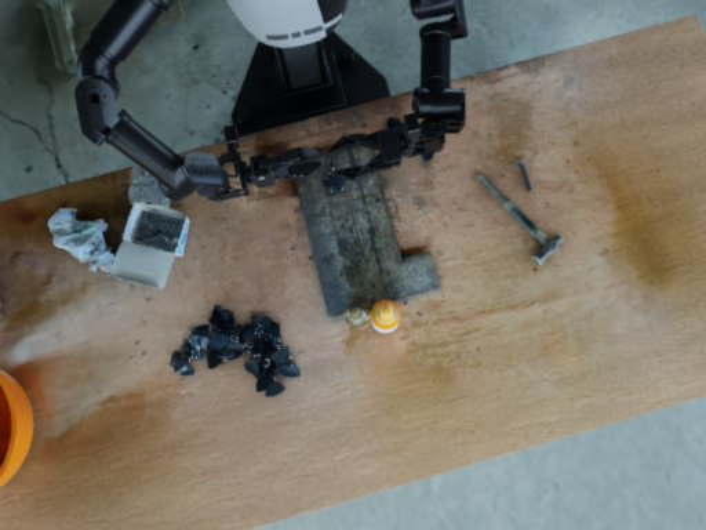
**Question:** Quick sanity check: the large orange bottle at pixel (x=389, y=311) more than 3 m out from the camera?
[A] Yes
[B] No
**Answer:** B

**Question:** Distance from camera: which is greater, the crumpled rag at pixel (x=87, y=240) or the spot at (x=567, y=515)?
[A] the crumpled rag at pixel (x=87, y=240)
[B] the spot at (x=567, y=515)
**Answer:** B

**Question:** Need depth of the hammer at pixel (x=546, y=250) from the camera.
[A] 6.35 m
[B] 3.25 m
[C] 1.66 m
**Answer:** C

